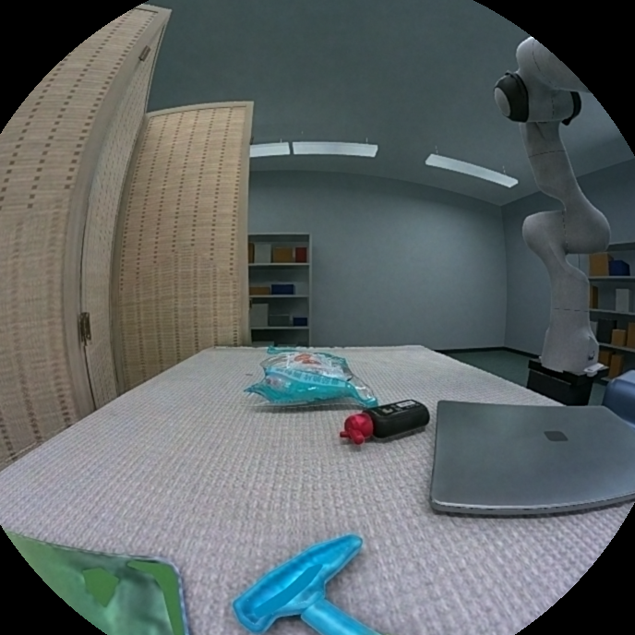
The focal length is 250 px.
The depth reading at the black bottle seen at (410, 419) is 249 mm.
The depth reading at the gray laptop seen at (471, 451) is 182 mm.
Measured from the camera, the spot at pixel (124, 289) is 696 mm away.
